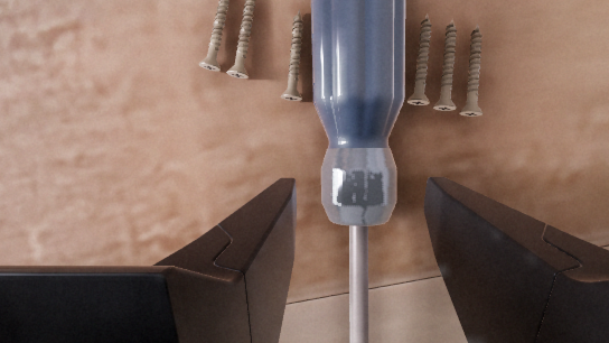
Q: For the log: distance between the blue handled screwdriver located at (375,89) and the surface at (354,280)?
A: Just about 0.057 metres.
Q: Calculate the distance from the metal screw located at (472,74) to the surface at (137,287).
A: About 0.125 metres.
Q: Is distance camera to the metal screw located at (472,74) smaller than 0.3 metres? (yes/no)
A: Yes.
